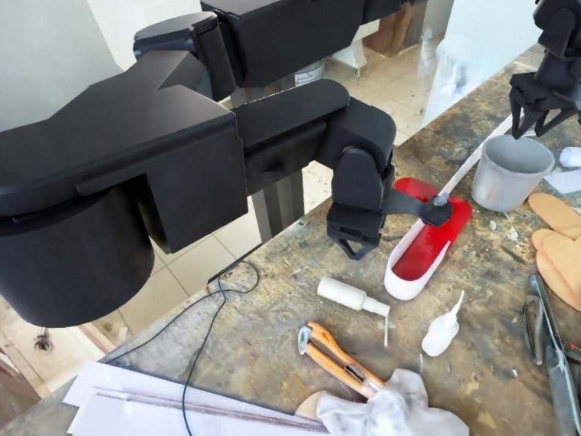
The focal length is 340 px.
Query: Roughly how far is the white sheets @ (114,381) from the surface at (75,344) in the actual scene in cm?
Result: About 58.6 centimetres apart.
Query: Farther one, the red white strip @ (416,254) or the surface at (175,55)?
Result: The red white strip @ (416,254), I'd say.
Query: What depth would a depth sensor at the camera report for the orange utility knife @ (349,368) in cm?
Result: It's about 48.4 centimetres away.
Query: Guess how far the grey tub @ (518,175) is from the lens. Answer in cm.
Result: The camera is 58.8 centimetres from the grey tub @ (518,175).
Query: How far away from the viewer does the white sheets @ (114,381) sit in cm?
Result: 51.3 centimetres.
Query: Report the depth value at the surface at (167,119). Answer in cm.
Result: Roughly 23.4 centimetres from the viewpoint.
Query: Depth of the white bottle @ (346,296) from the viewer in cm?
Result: Roughly 54.8 centimetres.
